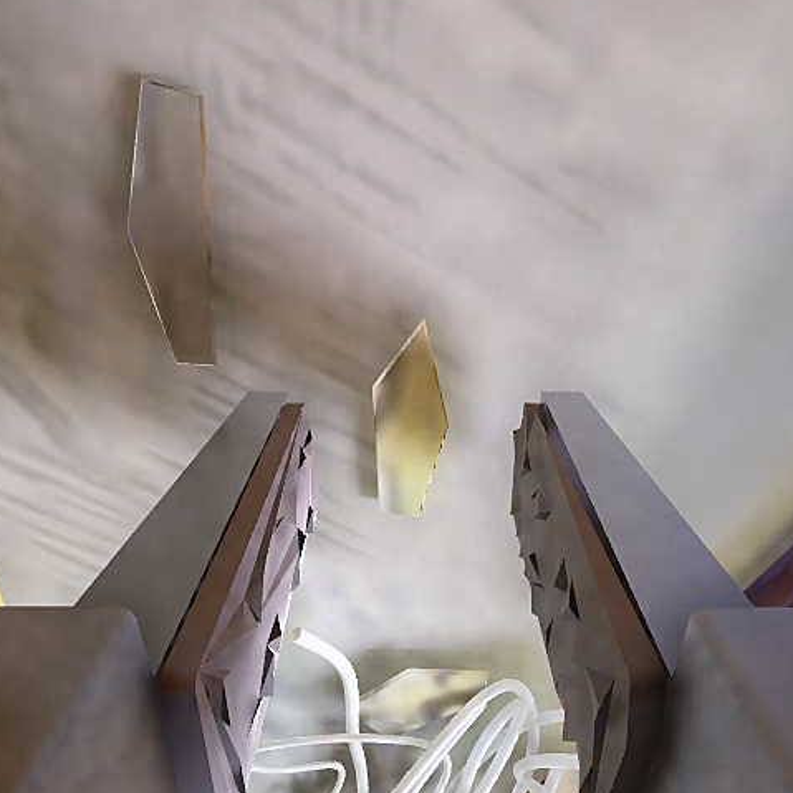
[request] Looking down the gripper's axis, how far ahead of the tips is the spot at pixel (411, 495) (cm)?
[reply] 0.8 centimeters
[request] Which way to the spot at pixel (161, 128) from the tool tip, left or right?
[reply] Left
[request] how should the end effector move to reach the spot at pixel (194, 214), relative to itself
Report lengths in cm.
[reply] Left by 2.3 centimeters / up by 2.5 centimeters / forward by 0.8 centimeters
[request] The spot at pixel (411, 495) relative to the end effector axis, up/down, as seen from the wrist camera (cm)?
[reply] Down by 0.9 centimeters
[request] Estimate how much forward motion is left before the fingertips draw level with the spot at pixel (161, 128). Report lengths in cm.
[reply] 0.8 centimeters
[request] For the hand to aim right at the spot at pixel (161, 128), up or down according to its camera?
[reply] Up
